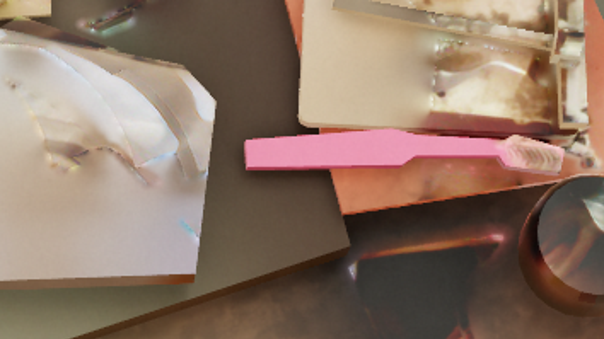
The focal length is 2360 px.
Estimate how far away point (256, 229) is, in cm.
100.8
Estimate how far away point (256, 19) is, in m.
1.030
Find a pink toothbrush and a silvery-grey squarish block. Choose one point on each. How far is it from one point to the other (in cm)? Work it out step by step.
Pink toothbrush: at (272, 155), depth ≈ 100.6 cm
Silvery-grey squarish block: at (34, 183), depth ≈ 96.8 cm
Gap in the image plane ≈ 9.8 cm
Depth gap = 100.6 - 96.8 = 3.8 cm
Distance = √(gap in the image plane² + depth gap²) = √(9.8² + 3.8²) = 10.5 cm
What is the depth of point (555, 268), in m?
0.996
